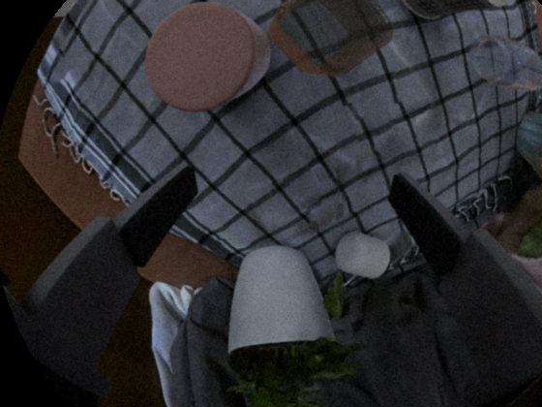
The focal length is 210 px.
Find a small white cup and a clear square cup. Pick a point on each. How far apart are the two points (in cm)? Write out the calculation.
Small white cup: pixel (375, 263), depth ≈ 29.2 cm
Clear square cup: pixel (323, 35), depth ≈ 9.0 cm
Gap across the image ≈ 20.2 cm
Depth gap = 29.2 − 9.0 = 20.2 cm
Straight-line distance = √(gap across the image² + depth gap²) = √(20.2² + 20.2²) = 28.6 cm
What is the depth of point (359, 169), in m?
0.26
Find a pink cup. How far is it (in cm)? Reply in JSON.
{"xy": [236, 56], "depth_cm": 8.1}
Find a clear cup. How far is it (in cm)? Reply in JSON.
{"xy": [496, 63], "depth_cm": 16.8}
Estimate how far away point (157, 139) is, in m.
0.19
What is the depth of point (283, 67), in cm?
17.5
